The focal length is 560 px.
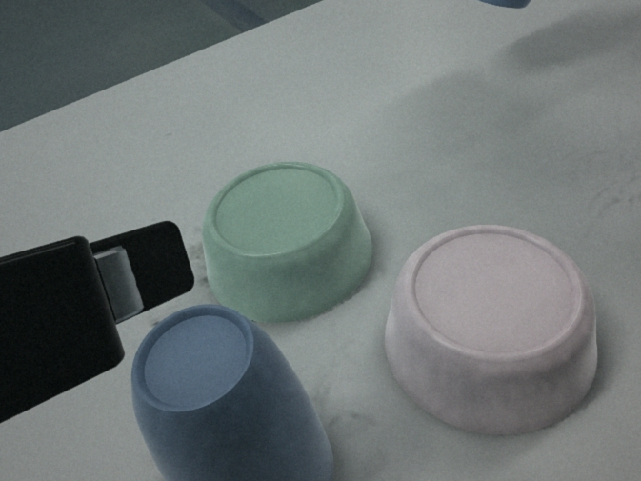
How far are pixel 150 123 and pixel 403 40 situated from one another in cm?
27.0

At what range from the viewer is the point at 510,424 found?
0.28 m

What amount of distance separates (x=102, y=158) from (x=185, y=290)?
39.5cm

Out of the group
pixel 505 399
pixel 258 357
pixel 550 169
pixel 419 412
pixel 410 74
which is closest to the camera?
pixel 258 357

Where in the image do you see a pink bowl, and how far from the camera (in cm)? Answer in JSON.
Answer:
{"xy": [481, 369], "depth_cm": 26.1}

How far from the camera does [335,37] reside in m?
0.61

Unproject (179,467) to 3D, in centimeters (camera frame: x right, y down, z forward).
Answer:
(-5.2, 8.4, 21.1)

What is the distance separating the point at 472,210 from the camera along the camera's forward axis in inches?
15.56

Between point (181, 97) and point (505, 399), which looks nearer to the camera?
point (505, 399)

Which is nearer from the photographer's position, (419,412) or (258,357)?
(258,357)

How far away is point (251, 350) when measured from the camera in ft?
0.68

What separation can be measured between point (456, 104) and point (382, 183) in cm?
11.9

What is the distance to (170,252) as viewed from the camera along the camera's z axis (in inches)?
6.34

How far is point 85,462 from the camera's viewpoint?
308 mm

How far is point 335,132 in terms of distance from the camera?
0.49 m

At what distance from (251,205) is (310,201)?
1.51 inches

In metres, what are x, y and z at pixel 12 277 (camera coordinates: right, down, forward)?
(-0.054, 0.006, 0.100)

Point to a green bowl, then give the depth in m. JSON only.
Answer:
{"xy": [282, 234], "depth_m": 0.341}

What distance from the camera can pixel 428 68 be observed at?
0.54m
